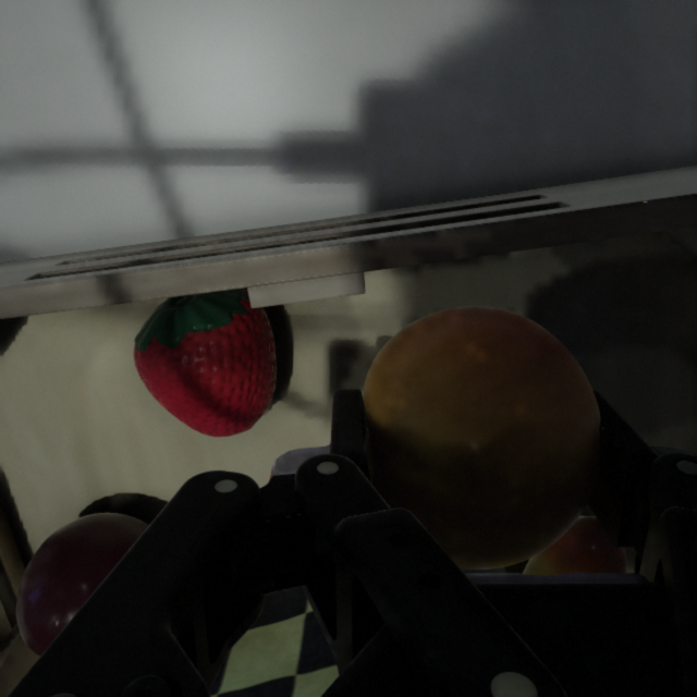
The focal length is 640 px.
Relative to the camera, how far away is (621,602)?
8.9cm

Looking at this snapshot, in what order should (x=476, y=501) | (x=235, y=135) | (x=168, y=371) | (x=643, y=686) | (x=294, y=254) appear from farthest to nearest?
(x=235, y=135) > (x=168, y=371) > (x=294, y=254) > (x=476, y=501) > (x=643, y=686)

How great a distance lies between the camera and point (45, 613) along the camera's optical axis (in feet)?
0.65

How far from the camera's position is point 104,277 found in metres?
0.17

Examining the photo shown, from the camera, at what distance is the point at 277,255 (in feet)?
0.53

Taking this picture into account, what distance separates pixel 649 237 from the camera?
20.7cm

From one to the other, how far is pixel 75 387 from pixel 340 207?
0.11 m

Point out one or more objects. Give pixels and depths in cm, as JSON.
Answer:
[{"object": "red toy strawberry", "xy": [214, 383], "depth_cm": 18.3}]

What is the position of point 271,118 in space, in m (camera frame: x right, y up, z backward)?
(-0.024, 0.072, -0.201)

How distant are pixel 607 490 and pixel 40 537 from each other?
0.692ft

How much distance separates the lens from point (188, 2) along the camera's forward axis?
19.1 cm

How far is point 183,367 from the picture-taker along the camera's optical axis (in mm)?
180

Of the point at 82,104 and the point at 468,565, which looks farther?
the point at 82,104

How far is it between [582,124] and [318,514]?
157 mm

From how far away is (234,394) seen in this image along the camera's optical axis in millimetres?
187

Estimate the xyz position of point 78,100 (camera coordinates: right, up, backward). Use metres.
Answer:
(-0.084, 0.077, -0.200)

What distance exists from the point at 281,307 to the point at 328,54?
8.0 centimetres

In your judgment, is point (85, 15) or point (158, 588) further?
point (85, 15)
